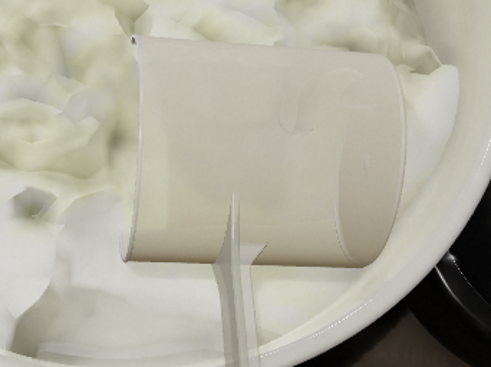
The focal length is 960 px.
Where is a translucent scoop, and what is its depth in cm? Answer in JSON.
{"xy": [323, 142], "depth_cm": 17.6}
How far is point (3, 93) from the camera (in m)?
0.199
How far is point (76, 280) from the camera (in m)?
0.200
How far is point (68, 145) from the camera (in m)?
0.199
